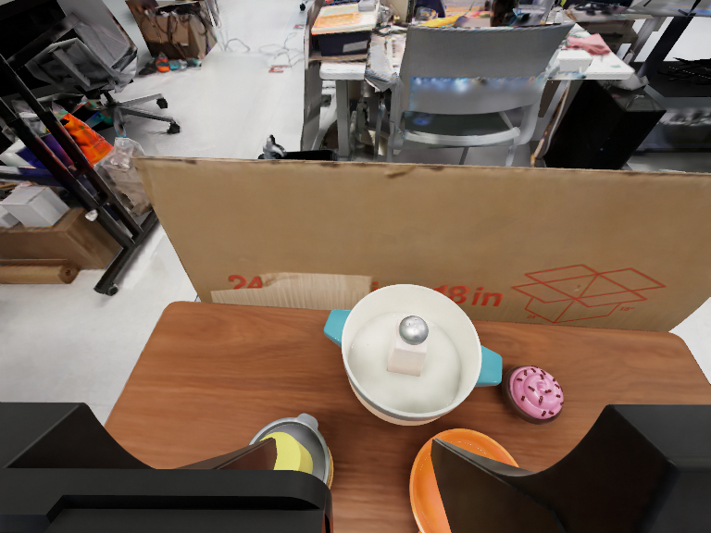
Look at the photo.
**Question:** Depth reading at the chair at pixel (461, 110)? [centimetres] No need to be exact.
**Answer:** 100

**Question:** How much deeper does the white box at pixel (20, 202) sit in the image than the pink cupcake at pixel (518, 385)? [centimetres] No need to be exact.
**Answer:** 83

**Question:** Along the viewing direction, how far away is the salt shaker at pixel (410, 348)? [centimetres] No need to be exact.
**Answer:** 27

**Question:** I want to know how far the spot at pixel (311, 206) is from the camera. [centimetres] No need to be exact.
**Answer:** 30

